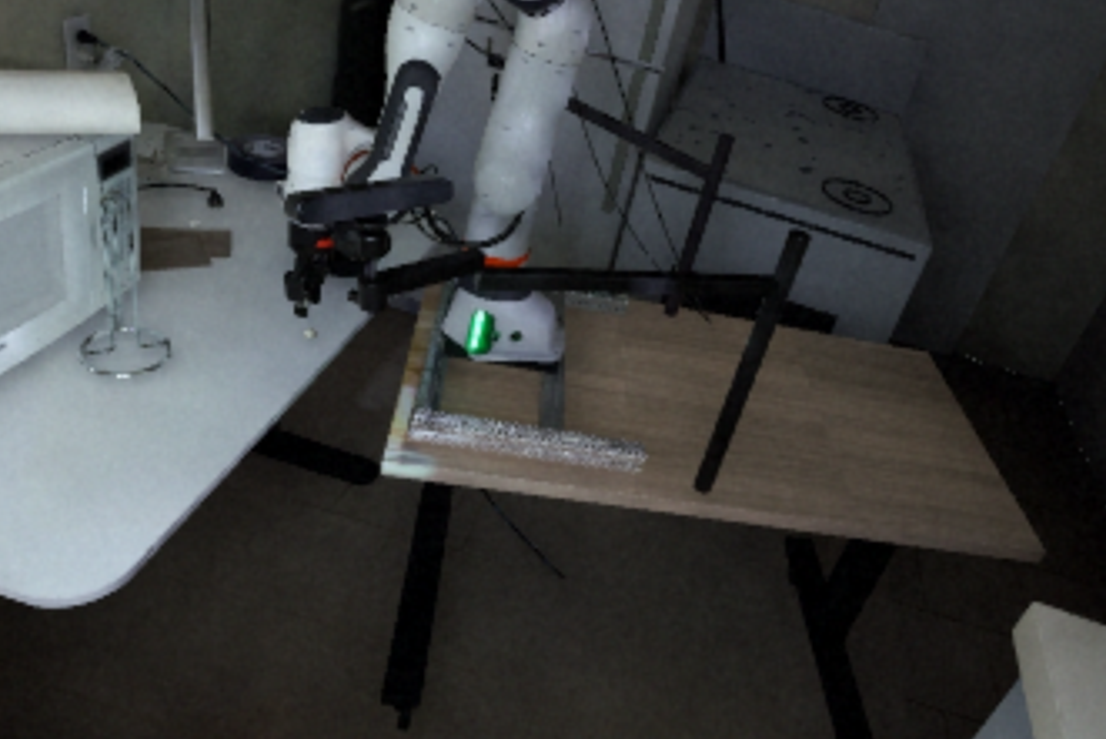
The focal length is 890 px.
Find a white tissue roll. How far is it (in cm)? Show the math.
Pixel: (25, 101)
Edges: (15, 70), (15, 133)
Span in the image = 133 - 70 = 63 px
True span ≈ 8.9 cm
Distance = focal length × true span / span in the image = 890 × 8.9 / 63 = 125.7 cm
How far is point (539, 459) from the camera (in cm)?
144.7
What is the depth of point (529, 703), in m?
1.91
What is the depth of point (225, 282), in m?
1.64
